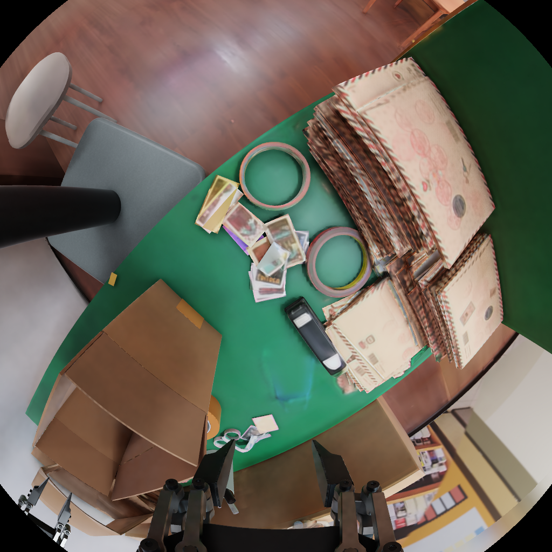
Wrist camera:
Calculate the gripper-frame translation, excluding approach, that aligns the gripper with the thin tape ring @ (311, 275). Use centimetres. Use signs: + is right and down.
[4.8, -14.1]
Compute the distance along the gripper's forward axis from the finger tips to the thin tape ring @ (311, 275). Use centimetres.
15.0
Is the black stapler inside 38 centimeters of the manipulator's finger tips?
Yes
